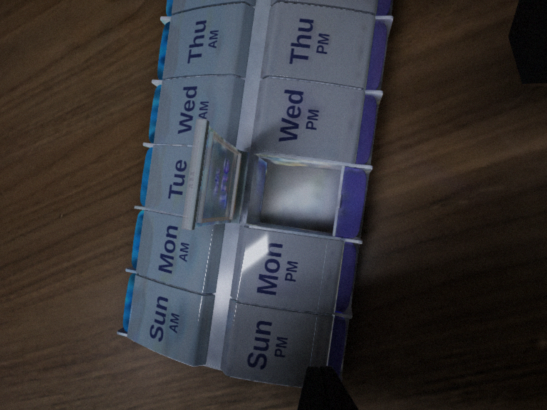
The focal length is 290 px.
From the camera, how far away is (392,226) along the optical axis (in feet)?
0.44

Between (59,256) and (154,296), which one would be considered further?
(59,256)

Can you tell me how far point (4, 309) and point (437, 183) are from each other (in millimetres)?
265

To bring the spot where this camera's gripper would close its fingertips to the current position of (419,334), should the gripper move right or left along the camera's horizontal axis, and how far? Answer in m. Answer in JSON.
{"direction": "right", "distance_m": 0.052}

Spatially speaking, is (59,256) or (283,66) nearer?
(283,66)

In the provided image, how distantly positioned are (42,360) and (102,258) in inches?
3.03

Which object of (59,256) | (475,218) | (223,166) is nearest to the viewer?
(223,166)

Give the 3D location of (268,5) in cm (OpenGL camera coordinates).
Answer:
(-0.2, 8.8, -12.6)

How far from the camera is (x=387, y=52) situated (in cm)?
13.8

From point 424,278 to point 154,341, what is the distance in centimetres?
12.7

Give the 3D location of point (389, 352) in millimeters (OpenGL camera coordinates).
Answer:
(54, -69, -133)

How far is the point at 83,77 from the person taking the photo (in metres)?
0.18

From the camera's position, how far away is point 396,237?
5.28 inches

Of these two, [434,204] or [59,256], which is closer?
[434,204]

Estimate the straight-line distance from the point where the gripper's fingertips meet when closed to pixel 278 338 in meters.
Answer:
0.03

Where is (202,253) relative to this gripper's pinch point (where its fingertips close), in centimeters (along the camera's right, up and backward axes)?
(-4.6, 3.6, -2.8)

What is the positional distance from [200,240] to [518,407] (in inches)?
6.03

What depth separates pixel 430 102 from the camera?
13.3 cm

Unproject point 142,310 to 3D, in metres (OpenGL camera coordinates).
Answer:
(-0.062, -0.050, -0.136)

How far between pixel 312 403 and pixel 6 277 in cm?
21.1

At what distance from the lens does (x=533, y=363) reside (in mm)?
121

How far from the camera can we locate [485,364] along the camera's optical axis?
125 mm

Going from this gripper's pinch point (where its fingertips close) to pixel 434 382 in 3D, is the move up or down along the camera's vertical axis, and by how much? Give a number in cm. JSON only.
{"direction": "down", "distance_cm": 2.2}

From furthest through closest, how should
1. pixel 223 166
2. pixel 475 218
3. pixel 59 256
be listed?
pixel 59 256
pixel 475 218
pixel 223 166

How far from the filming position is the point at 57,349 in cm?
17.4

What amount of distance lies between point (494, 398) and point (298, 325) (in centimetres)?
9.1

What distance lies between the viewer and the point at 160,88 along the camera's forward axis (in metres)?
0.14
